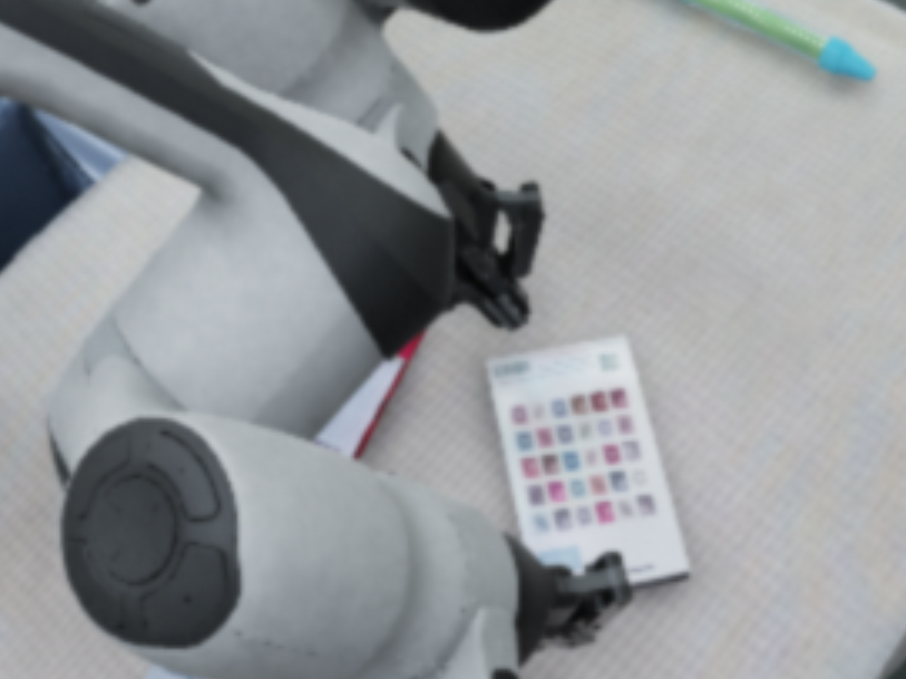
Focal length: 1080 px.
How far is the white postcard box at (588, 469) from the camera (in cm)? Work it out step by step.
Real size ≈ 9.3 cm
Edge pixels: (512, 485), (657, 455)
Apparent size = √((657 − 512)² + (485 − 455)²) = 148 px
Depth = focal length × real size ÷ apparent size = 1080 × 9.3 ÷ 148 = 67.9 cm
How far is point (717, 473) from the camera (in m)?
0.688
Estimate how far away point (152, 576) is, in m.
0.296
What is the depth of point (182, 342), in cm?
35.3
